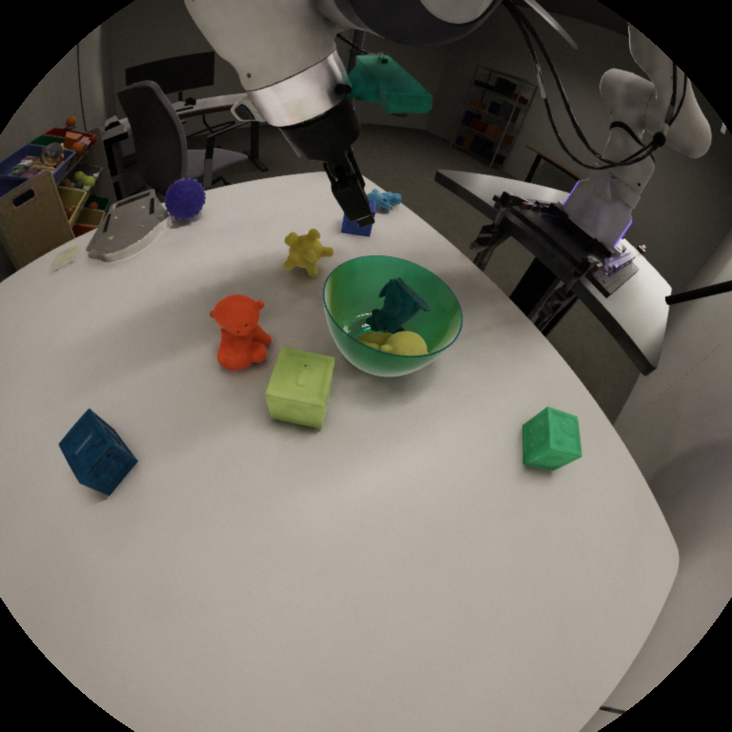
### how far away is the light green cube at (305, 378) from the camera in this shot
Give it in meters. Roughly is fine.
It's about 0.27 meters away.

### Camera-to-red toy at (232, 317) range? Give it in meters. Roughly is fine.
Close to 0.27 meters.

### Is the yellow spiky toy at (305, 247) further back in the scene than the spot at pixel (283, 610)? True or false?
True

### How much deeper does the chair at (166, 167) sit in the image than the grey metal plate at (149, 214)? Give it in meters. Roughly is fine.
Close to 0.66 meters.

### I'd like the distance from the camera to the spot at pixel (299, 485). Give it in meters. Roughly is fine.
I'd estimate 0.26 meters.

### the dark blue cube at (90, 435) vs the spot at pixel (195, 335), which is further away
It would be the spot at pixel (195, 335).

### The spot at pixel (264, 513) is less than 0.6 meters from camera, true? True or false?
True

